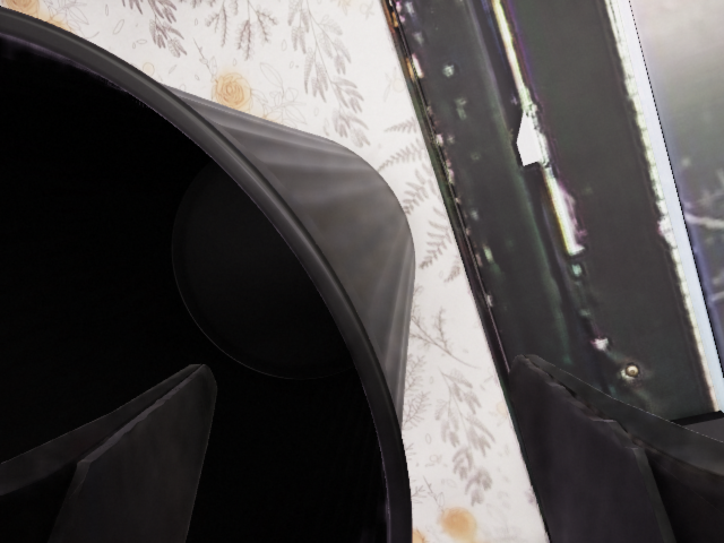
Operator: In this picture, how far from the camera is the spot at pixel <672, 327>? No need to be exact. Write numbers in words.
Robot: thirty-six centimetres
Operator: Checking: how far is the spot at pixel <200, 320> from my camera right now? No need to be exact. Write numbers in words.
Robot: forty-three centimetres
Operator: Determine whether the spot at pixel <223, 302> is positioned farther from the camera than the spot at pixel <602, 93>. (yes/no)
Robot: yes
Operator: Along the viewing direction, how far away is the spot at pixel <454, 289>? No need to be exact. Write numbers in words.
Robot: thirty-nine centimetres
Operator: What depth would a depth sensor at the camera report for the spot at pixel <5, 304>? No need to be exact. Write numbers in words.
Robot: twenty-eight centimetres
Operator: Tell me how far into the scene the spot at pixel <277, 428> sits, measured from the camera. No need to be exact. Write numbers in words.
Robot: thirty-six centimetres
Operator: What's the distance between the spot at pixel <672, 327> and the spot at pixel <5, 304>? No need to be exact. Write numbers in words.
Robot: thirty-nine centimetres
